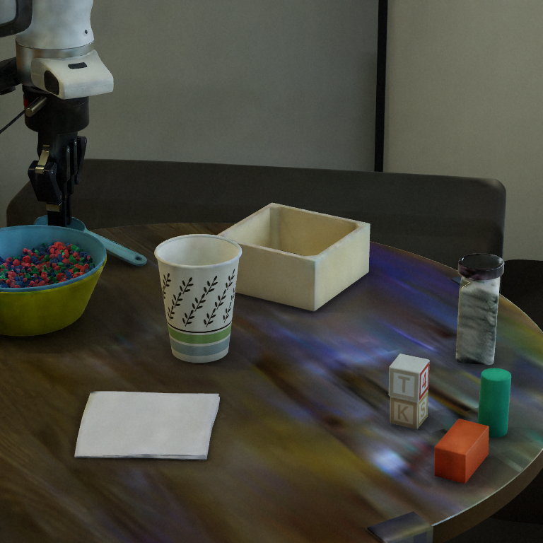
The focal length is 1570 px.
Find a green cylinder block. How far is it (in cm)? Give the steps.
Location: (493, 416)
Edges: (491, 437), (496, 368)
Apparent size = √((496 − 491)² + (437 − 368)²) = 69 px
Actual size ≈ 6.5 cm
Depth = focal length × actual size / apparent size = 1570 × 6.5 / 69 = 147.9 cm
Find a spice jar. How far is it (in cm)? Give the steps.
Location: (483, 311)
Edges: (457, 318), (496, 321)
Apparent size = √((496 − 457)² + (321 − 318)²) = 39 px
Actual size ≈ 4.0 cm
Depth = focal length × actual size / apparent size = 1570 × 4.0 / 39 = 161.0 cm
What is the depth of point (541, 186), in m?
3.225
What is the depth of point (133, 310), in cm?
173.1
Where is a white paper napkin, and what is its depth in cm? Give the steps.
Location: (117, 416)
Edges: (80, 424), (212, 426)
Apparent size = √((212 − 80)² + (426 − 424)²) = 132 px
Actual size ≈ 12.5 cm
Depth = focal length × actual size / apparent size = 1570 × 12.5 / 132 = 148.7 cm
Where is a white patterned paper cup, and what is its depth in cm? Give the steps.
Location: (202, 269)
Edges: (197, 234), (197, 362)
Apparent size = 362 − 234 = 128 px
Actual size ≈ 13.4 cm
Depth = focal length × actual size / apparent size = 1570 × 13.4 / 128 = 164.4 cm
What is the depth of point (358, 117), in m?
3.218
